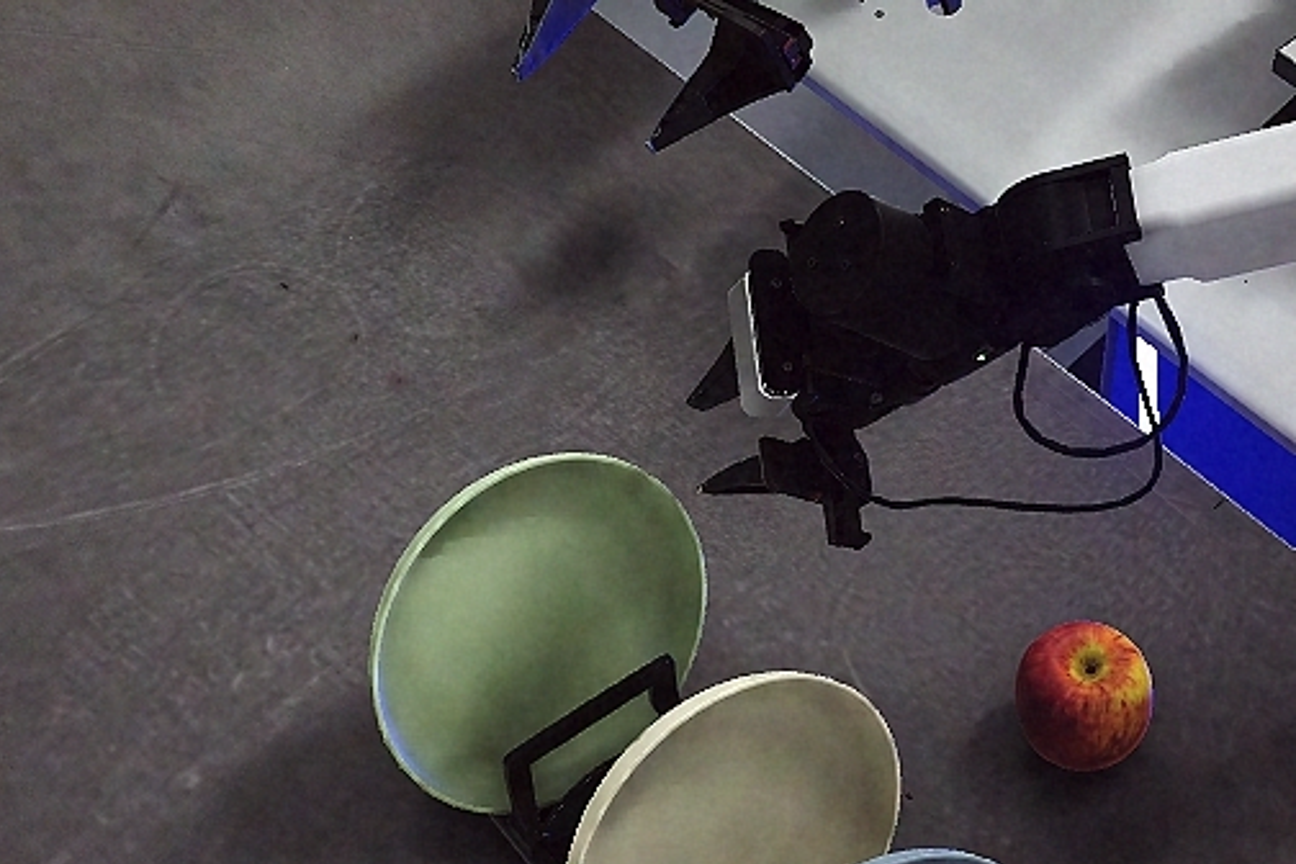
[request] Can you tell whether the red apple at pixel x=1094, y=672 is broader than 0.044 metres?
[reply] Yes.
